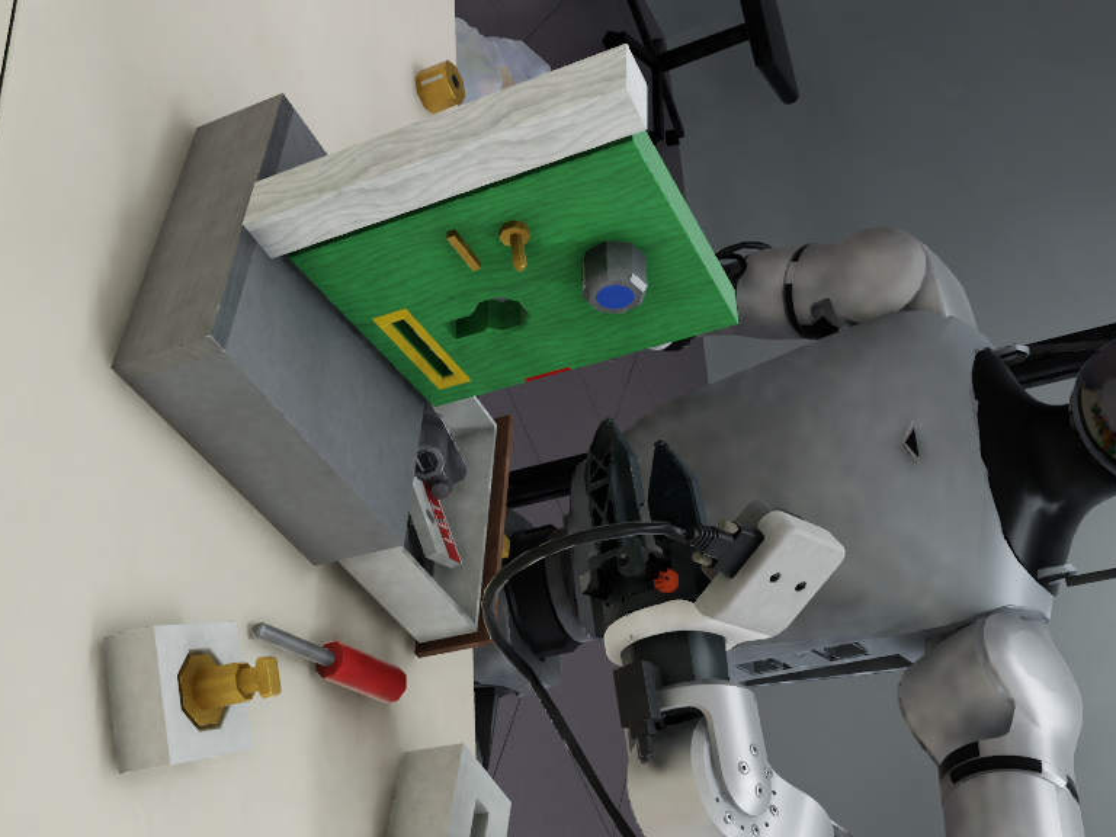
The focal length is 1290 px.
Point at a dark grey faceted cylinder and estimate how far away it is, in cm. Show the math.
Position in the image: (615, 276)
Edges: (614, 241), (614, 313)
Size in the image = 313 − 241 = 72 px
Real size ≈ 3.1 cm
Distance from the camera = focal length × real size / size in the image = 1290 × 3.1 / 72 = 55.5 cm
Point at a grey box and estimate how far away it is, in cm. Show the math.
Position in the image: (275, 349)
Edges: (253, 506), (598, 53)
Size in the image = √((598 − 253)² + (506 − 53)²) = 569 px
Real size ≈ 24.6 cm
Distance from the camera = focal length × real size / size in the image = 1290 × 24.6 / 569 = 55.8 cm
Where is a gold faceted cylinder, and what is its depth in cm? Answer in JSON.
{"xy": [449, 85], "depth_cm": 86.9}
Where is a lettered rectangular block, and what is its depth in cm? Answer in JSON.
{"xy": [429, 509], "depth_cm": 68.6}
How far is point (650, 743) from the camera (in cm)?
55.3
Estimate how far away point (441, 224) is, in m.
0.540
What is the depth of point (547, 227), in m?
0.541
